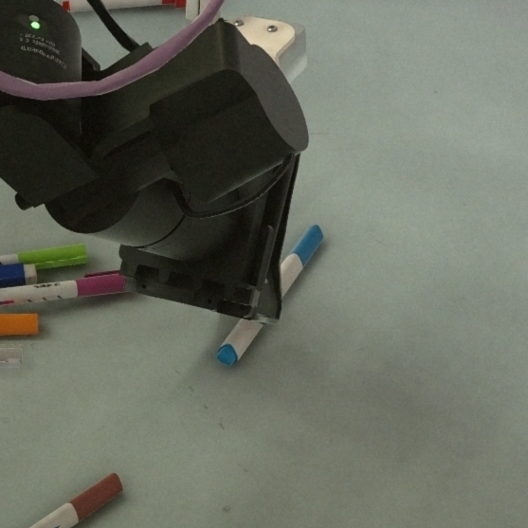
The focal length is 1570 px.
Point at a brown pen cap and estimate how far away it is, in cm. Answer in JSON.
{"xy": [109, 487], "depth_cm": 82.6}
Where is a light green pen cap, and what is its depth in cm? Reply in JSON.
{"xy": [69, 255], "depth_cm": 94.4}
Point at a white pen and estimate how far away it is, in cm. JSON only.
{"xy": [235, 348], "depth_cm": 90.1}
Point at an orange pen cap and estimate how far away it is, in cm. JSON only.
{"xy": [4, 320], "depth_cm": 90.1}
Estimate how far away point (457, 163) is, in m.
1.05
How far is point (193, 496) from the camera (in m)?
0.84
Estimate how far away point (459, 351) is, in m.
0.93
